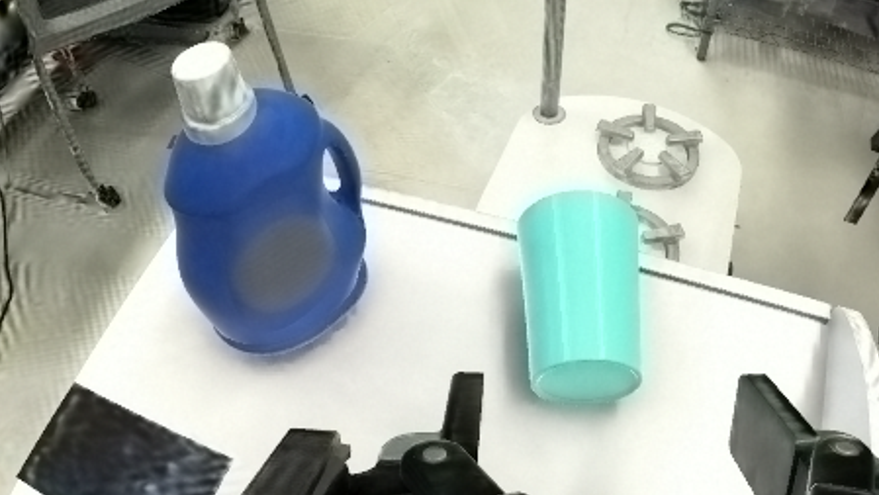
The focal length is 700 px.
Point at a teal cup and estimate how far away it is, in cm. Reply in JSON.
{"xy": [564, 351], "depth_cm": 23.0}
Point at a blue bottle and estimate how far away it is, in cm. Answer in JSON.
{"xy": [265, 208], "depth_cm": 20.9}
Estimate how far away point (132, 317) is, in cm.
28.0
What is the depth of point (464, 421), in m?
0.14
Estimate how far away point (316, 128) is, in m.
0.22
